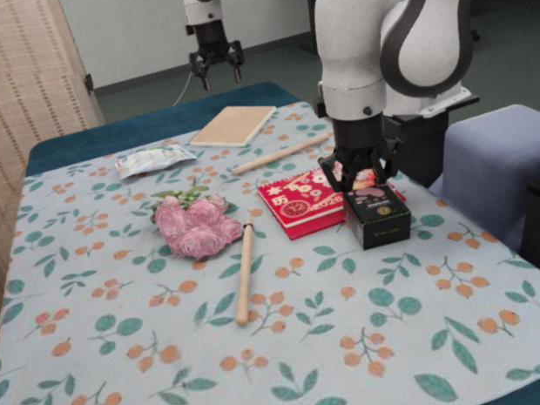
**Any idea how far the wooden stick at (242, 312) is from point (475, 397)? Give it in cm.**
Best guess: 28.8 cm.

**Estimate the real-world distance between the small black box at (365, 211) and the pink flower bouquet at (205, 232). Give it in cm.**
Just about 24.7 cm.

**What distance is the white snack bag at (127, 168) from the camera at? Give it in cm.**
103.3 cm or so.

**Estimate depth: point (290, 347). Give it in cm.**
I'd say 58.2 cm.

